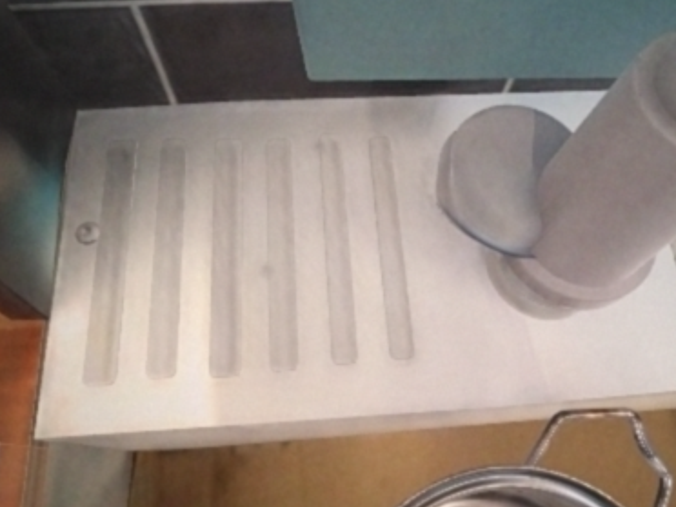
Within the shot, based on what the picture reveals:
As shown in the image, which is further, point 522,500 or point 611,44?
point 522,500

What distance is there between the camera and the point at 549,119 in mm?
165

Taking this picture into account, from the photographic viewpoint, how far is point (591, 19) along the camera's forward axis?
127 mm

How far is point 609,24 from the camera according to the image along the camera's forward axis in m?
0.13

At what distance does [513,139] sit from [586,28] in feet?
0.12

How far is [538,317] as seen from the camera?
0.18 metres

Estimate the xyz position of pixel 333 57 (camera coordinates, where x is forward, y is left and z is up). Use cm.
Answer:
(13.7, 0.1, 4.9)

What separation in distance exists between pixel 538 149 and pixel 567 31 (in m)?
0.04

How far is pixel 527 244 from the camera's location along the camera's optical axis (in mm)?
162

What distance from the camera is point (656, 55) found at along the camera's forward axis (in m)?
0.11

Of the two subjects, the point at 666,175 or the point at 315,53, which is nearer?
the point at 666,175

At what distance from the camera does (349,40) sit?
0.13m

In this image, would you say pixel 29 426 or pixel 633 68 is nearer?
pixel 633 68

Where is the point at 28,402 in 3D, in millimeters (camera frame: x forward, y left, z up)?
(169, 91, -44)

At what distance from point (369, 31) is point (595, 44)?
58 mm

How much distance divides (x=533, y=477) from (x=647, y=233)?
0.220 ft

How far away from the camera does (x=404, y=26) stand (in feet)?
0.42
